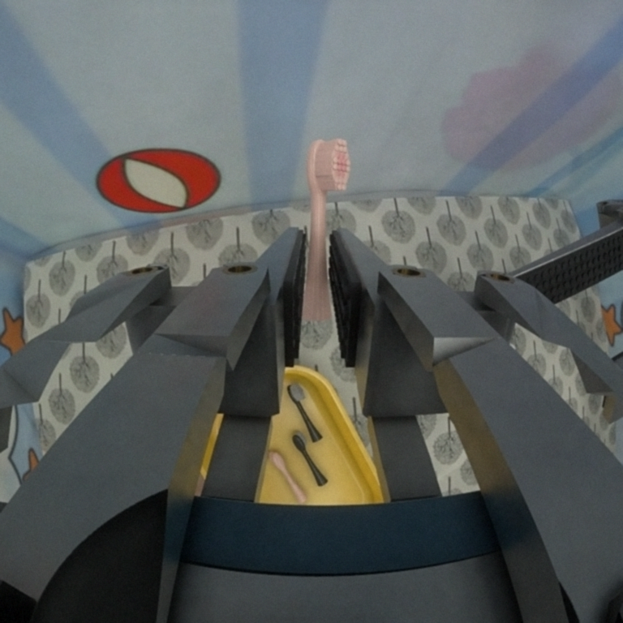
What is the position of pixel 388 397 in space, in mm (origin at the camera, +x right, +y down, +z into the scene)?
(14, 16, 55)

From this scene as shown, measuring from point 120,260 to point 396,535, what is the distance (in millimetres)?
447

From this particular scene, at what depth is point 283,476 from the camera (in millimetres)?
353

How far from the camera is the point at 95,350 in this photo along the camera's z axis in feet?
1.144

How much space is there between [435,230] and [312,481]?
1.246ft

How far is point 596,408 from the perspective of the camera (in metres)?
0.429

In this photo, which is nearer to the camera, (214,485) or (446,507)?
(446,507)

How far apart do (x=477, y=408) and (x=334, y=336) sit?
37.1 centimetres

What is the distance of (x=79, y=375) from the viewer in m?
0.340

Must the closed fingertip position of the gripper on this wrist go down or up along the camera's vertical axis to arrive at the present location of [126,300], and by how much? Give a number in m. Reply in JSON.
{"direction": "down", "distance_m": 0.022}

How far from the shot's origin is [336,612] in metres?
0.011

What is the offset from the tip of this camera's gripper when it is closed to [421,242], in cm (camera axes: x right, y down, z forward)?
(15.2, -7.3, 29.4)

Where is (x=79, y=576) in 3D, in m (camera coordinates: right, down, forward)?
(-0.013, 0.015, 0.010)

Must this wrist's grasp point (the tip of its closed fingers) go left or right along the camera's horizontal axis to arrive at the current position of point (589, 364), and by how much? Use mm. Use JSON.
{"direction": "right", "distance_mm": 29}

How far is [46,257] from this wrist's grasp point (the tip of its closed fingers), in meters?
0.458

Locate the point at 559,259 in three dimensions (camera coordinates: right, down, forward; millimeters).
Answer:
(106, -22, 107)

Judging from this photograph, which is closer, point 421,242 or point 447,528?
point 447,528

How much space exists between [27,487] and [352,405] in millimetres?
388

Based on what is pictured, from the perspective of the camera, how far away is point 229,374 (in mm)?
53

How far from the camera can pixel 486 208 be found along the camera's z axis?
1.488 ft

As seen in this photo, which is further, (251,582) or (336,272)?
(336,272)

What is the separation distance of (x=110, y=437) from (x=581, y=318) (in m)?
0.677

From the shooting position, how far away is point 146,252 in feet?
1.237

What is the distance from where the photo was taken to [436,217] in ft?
1.430

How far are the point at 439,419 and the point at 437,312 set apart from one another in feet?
1.355

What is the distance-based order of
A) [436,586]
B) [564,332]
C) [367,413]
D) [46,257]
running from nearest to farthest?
[436,586] → [564,332] → [367,413] → [46,257]

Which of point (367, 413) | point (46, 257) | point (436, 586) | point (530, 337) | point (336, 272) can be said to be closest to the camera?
point (436, 586)
